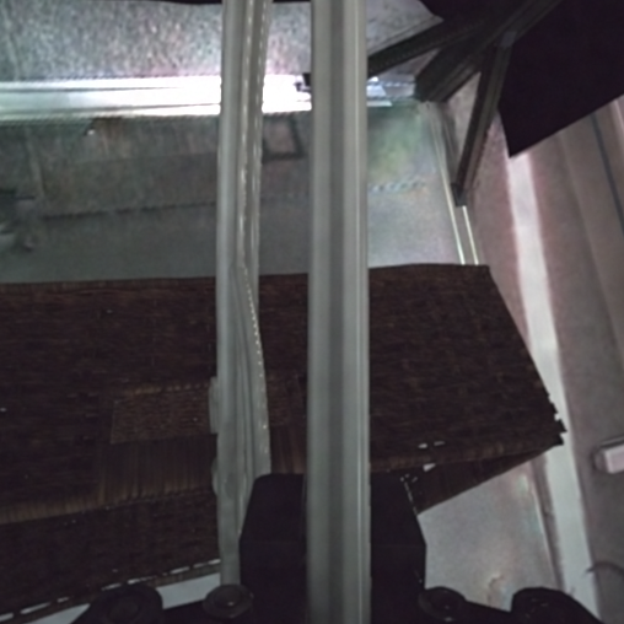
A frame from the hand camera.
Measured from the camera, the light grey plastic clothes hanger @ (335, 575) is 5.7 centimetres away.
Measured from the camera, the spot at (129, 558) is 41.9 centimetres away.
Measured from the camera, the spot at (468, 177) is 132.6 centimetres away.
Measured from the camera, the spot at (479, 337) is 29.3 centimetres away.
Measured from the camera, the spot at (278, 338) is 26.5 centimetres away.
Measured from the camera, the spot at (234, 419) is 15.1 centimetres away.
